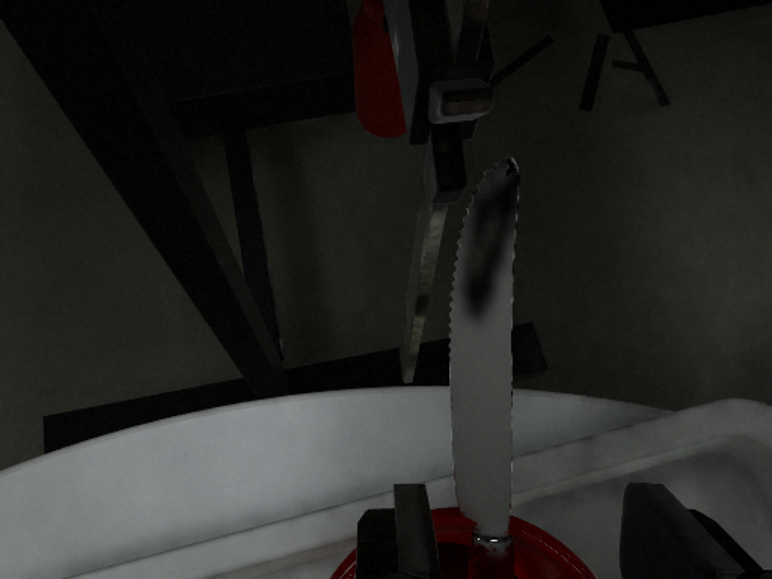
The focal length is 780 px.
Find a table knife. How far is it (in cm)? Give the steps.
Position in the image: (496, 226)
Edges: (449, 367), (512, 368)
Span in the image = sqrt((512 - 449)**2 + (368 - 367)**2) = 63 px
Physical span ~ 1.6 cm
Distance from the camera = focal length * physical span / span in the image = 780 * 1.6 / 63 = 19.8 cm
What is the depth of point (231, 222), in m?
1.139
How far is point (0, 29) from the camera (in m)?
1.243
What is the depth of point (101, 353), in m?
1.071
